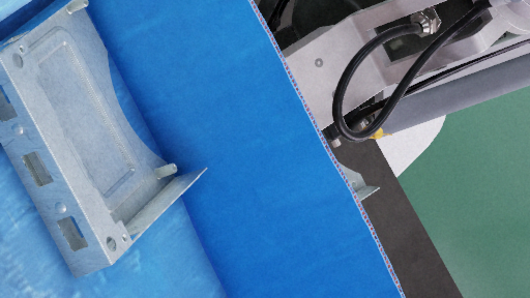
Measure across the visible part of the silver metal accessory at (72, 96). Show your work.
Actual size ≈ 11.8 cm
Edges: (31, 18), (144, 231)
Apparent size = √((144 - 31)² + (231 - 18)²) = 241 px
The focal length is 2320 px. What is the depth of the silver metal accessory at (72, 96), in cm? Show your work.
Distance = focal length × actual size / apparent size = 2320 × 11.8 / 241 = 113.6 cm
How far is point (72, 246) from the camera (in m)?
1.103
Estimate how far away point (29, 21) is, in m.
1.131
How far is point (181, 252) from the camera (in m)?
1.185
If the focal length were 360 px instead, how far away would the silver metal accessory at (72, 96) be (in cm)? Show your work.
Distance = focal length × actual size / apparent size = 360 × 11.8 / 241 = 17.6 cm
